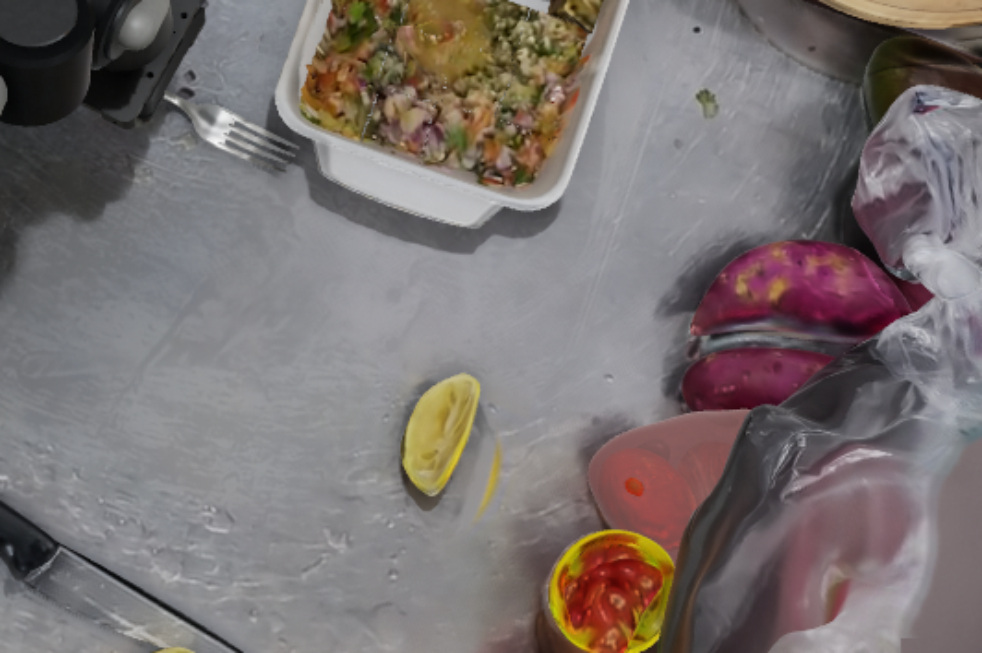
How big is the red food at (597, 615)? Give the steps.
Real size ≈ 6.0 cm
Endpoints: (579, 647), (630, 559)
Size in the image = √((630 - 579)² + (647 - 559)²) = 102 px
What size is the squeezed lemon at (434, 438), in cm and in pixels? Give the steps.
Real size ≈ 7.2 cm
Endpoints: (413, 481), (467, 374)
Size in the image = √((467 - 413)² + (481 - 374)²) = 120 px
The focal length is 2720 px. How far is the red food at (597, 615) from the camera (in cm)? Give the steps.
Distance = focal length × real size / size in the image = 2720 × 6.0 / 102 = 160.0 cm
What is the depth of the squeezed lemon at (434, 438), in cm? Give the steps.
Distance = focal length × real size / size in the image = 2720 × 7.2 / 120 = 163.2 cm
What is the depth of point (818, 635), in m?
1.45
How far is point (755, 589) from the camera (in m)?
1.51
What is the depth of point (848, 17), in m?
1.75
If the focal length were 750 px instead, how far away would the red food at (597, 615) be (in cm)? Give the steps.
Distance = focal length × real size / size in the image = 750 × 6.0 / 102 = 44.1 cm
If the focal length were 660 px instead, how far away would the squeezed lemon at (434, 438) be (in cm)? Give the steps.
Distance = focal length × real size / size in the image = 660 × 7.2 / 120 = 39.6 cm
